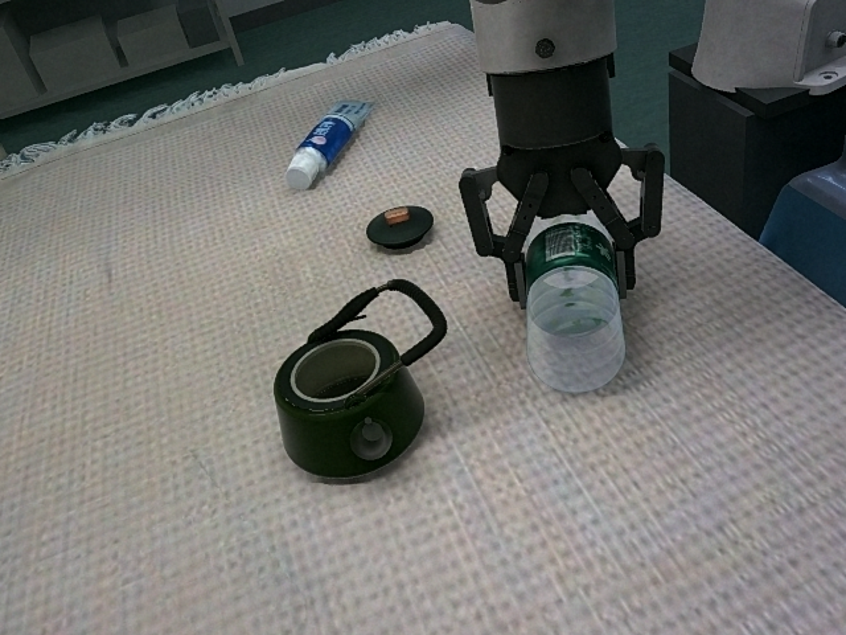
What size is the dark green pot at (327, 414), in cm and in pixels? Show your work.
Physical size ~ 13.6 cm
Edge pixels: (290, 459), (440, 309)
Apparent size = sqrt((440 - 290)**2 + (459 - 309)**2) = 212 px
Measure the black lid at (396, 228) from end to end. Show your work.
Physical size ~ 6.0 cm
Edge pixels: (369, 238), (433, 216)
Apparent size = sqrt((433 - 369)**2 + (238 - 216)**2) = 68 px
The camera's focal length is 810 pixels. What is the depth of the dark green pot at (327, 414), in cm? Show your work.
Depth = focal length * physical size / apparent size = 810 * 13.6 / 212 = 52.0 cm
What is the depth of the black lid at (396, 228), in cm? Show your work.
Depth = focal length * physical size / apparent size = 810 * 6.0 / 68 = 71.5 cm
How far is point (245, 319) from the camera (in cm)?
67.9
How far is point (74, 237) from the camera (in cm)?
86.2
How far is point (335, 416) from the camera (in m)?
0.487
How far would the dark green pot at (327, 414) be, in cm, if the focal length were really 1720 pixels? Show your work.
Depth = focal length * physical size / apparent size = 1720 * 13.6 / 212 = 110.3 cm
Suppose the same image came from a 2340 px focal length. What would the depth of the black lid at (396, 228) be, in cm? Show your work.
Depth = focal length * physical size / apparent size = 2340 * 6.0 / 68 = 206.5 cm
